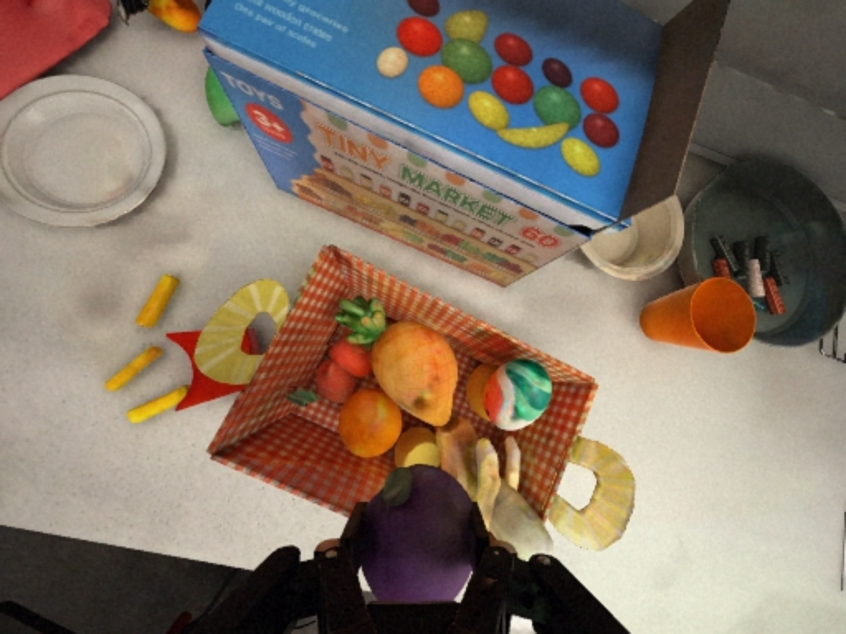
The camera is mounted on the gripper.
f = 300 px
Operator: How much space is there between your fingertips and the orange toy fruit at (402, 345)? In mm, please.
Robot: Approximately 119 millimetres.
Operator: For alignment with the orange cup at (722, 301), how should the TCP move sideways and vertically in the tool frame? In mm, please.
Robot: Shift it 342 millimetres right and 151 millimetres up.
Operator: The orange cup: still ahead of the fingertips after they advance 260 millimetres in the direction they face?
Robot: no
